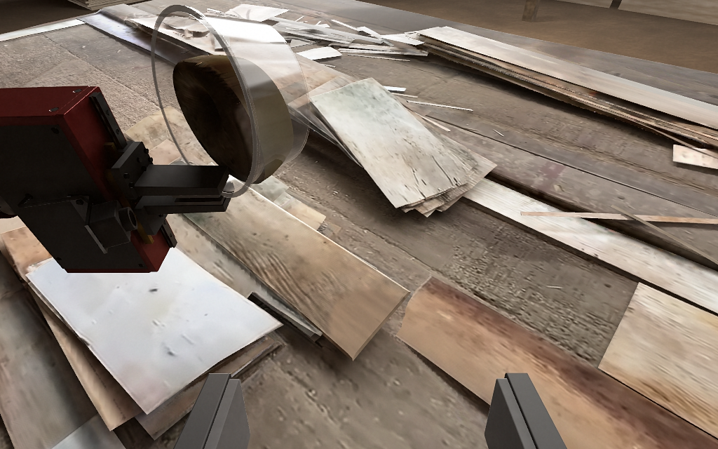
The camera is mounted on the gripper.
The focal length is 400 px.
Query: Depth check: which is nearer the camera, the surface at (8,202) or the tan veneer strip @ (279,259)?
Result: surface at (8,202)
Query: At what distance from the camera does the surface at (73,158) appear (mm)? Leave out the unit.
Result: 264
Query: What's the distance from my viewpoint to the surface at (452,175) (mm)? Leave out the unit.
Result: 632
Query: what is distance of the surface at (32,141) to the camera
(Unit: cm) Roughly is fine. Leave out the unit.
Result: 26
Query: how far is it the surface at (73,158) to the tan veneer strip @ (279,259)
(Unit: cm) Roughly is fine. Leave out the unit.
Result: 27
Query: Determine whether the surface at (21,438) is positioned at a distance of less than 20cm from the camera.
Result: Nope
